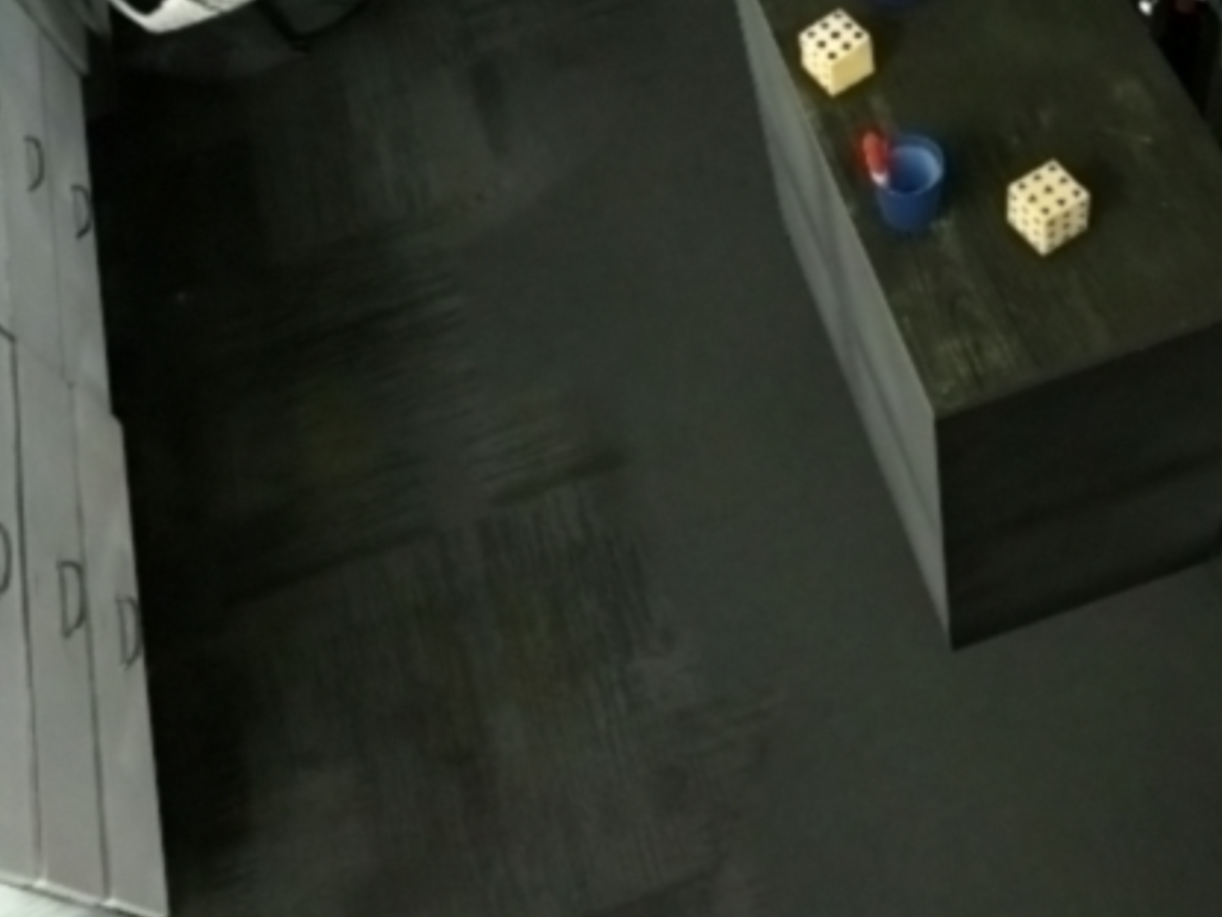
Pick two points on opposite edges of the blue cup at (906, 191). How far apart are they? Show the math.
True span ≈ 9.8 cm
Opposite edges: (906, 135), (906, 231)
Span in the image = 231 - 135 = 96 px
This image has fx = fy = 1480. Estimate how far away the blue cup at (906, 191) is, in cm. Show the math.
Depth = focal length * true span / span in the image = 1480 * 9.8 / 96 = 151.1 cm
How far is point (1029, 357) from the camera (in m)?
1.445
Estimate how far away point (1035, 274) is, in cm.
149.3
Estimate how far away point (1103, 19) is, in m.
1.653
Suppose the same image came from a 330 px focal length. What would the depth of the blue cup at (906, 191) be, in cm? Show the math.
Depth = focal length * true span / span in the image = 330 * 9.8 / 96 = 33.7 cm
